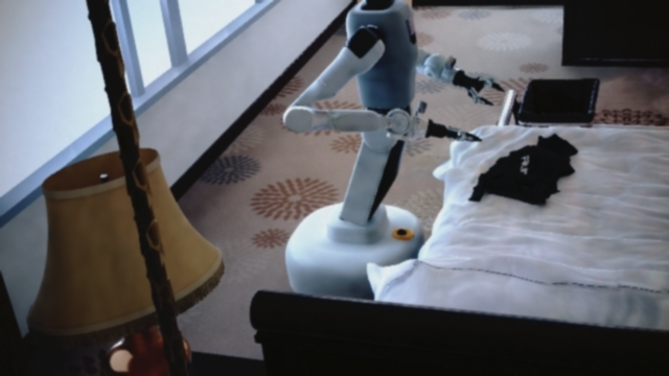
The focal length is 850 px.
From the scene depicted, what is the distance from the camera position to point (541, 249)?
2.675 meters

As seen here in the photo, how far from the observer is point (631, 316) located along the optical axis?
2.252 meters

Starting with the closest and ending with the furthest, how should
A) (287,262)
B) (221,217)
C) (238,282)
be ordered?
1. (287,262)
2. (238,282)
3. (221,217)

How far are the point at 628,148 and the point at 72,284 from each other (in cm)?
227.4

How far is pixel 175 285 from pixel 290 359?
403 millimetres

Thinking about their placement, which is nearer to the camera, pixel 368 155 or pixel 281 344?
pixel 281 344

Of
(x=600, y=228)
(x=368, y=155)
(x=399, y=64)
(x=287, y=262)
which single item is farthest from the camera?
(x=287, y=262)

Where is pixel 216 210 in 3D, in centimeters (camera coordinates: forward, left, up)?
(441.7, 61.4, -11.7)

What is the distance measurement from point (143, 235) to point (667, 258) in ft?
5.663

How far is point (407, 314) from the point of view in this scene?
146.7 centimetres

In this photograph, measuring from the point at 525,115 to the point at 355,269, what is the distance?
96.7cm

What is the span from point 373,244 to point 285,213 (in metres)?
0.965

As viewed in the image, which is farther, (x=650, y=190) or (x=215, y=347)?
(x=215, y=347)

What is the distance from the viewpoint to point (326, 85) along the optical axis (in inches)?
115.36

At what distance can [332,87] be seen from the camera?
293.4 centimetres

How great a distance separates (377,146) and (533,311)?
110.5 centimetres

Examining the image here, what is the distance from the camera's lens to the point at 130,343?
1.976m

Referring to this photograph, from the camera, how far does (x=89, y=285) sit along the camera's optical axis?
1.771 metres

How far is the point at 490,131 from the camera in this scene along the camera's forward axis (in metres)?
3.443

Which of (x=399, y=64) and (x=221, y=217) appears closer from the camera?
(x=399, y=64)

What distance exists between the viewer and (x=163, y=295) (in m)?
1.592

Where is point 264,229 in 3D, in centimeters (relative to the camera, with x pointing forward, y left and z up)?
(419.6, 34.5, -20.5)

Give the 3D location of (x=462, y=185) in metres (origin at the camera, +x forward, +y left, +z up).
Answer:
(3.123, -0.473, 0.010)
